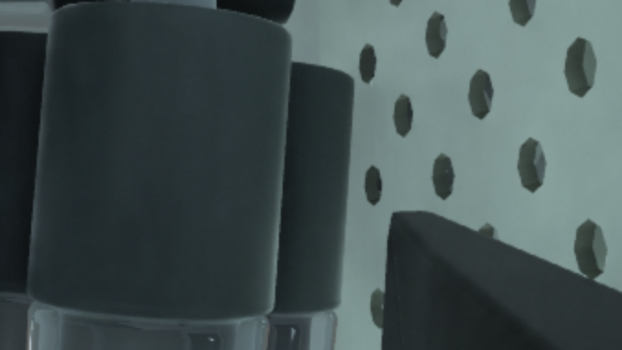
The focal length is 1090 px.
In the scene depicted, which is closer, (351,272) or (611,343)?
(611,343)

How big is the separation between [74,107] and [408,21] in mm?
37

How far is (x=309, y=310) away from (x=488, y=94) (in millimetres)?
42

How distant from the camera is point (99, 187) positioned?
0.080 m

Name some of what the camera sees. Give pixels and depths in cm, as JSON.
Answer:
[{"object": "dark grey sprayer", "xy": [202, 253], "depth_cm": 8.0}]

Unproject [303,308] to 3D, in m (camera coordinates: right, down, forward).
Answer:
(-0.001, 0.012, 0.101)

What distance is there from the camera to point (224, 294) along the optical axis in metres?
0.081

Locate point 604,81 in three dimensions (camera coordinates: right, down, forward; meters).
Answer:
(0.021, -0.007, 0.081)

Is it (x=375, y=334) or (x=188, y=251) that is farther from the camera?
(x=375, y=334)

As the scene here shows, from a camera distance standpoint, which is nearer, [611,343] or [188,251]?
[611,343]

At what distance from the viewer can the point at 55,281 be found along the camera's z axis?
3.19 inches

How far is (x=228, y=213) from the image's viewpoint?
8.1 cm

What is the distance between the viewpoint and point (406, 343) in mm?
62

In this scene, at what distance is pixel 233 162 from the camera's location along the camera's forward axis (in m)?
0.082

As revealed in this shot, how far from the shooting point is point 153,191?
0.260 ft

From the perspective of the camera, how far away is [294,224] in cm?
10.0
